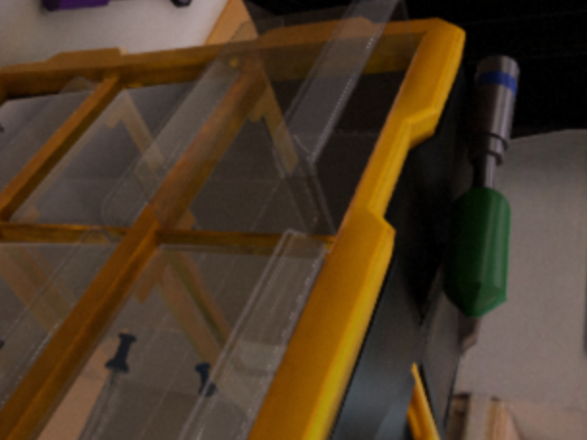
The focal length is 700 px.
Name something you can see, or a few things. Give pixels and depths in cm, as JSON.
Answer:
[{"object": "driver", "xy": [485, 207], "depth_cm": 28.9}, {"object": "socket", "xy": [487, 93], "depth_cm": 32.3}]

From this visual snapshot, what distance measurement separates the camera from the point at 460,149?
0.328 metres

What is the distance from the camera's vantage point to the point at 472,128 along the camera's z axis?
1.044 feet

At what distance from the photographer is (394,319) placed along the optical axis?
25.2 centimetres

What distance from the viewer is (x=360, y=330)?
0.718ft

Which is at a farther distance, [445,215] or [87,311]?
[445,215]

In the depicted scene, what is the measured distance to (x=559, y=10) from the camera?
5.621 ft

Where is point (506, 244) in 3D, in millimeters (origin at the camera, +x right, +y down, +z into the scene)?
(87, 10, 287)

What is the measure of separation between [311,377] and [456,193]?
0.150 m

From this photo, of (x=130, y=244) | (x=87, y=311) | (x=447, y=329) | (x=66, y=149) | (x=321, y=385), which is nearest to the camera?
(x=321, y=385)

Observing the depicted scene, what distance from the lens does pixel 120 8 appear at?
0.581m

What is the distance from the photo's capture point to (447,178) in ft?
1.011

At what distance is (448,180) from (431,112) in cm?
4.0

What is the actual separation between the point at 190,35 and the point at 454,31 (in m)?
0.402

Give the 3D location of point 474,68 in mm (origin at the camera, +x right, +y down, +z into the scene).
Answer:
(490, -411, 1905)

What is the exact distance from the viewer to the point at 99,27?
1.836 ft

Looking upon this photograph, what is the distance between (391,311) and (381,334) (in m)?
0.011

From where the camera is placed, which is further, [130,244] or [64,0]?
[64,0]
